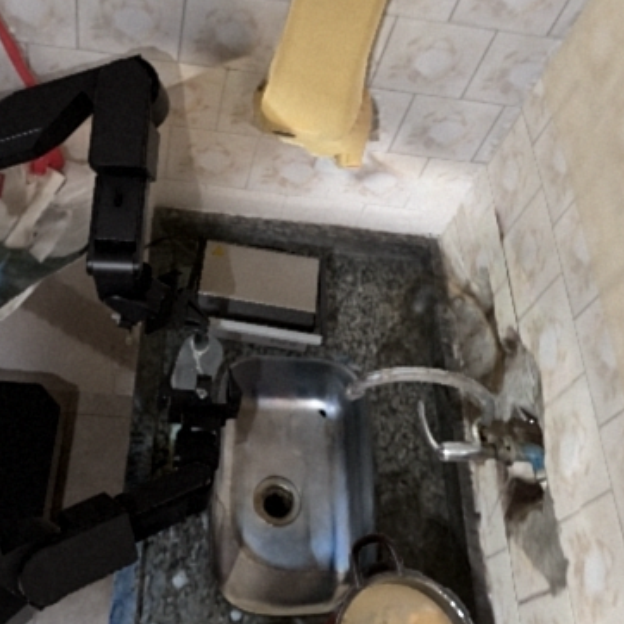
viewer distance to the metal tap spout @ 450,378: 121 cm.
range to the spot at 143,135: 116 cm.
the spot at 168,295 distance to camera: 129 cm.
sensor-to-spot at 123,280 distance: 119 cm.
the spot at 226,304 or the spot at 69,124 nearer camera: The spot at 69,124.
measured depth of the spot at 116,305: 124 cm.
